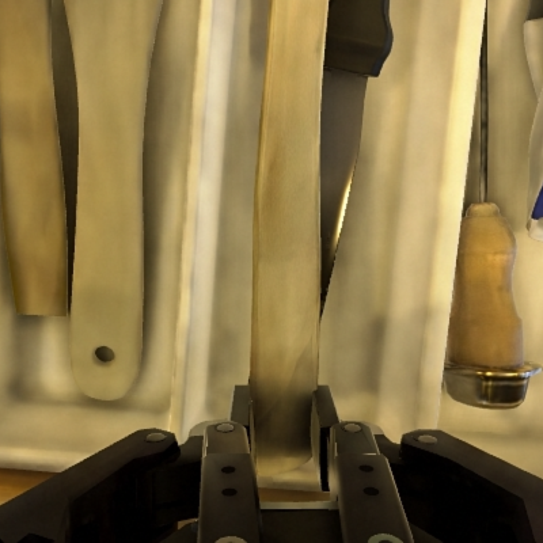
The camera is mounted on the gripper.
What is the distance that the fingertips are from the wooden spatula at x=35, y=283?
a) 7.5 centimetres b) 12.3 centimetres
Answer:
b) 12.3 centimetres
wrist view, fingers at the wooden spoon at x=101, y=30, up or down?
a) up b) down
Answer:
a) up
Still short of the wooden spoon at x=101, y=30 after the jaws advance 1.1 centimetres straight ahead?
a) Yes b) No
Answer:
a) Yes
Measure the sideways offset of the wooden handled utensil at x=492, y=321 from the jaws.
a) right by 8.6 centimetres b) left by 8.6 centimetres
Answer:
a) right by 8.6 centimetres
What is the remaining forward travel for the fingers to reach the wooden handled utensil at x=492, y=321?
a) 2.4 centimetres b) 4.1 centimetres c) 1.4 centimetres
Answer:
a) 2.4 centimetres
